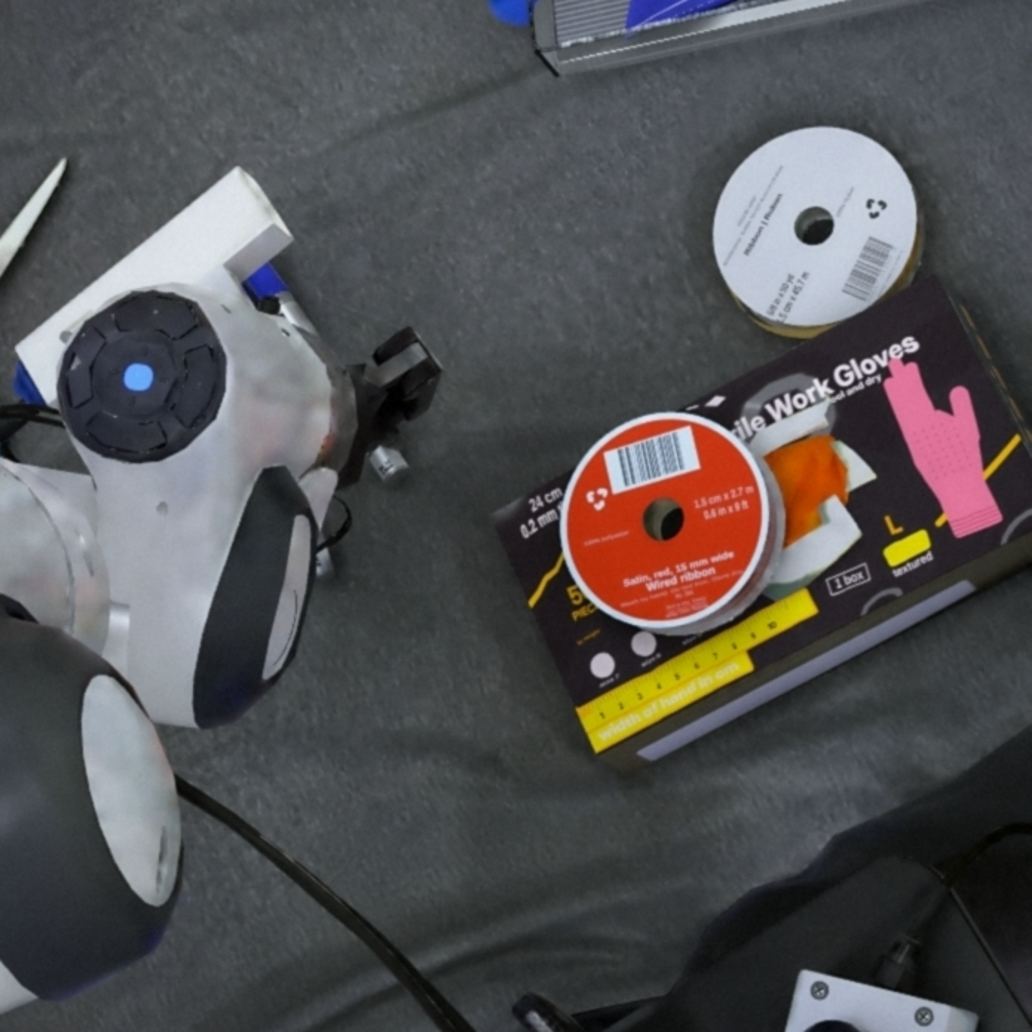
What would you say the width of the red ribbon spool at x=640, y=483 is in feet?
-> 0.3 ft
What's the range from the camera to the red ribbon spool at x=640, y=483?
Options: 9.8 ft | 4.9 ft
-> 4.9 ft
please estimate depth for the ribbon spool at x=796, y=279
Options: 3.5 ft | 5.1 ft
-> 5.1 ft
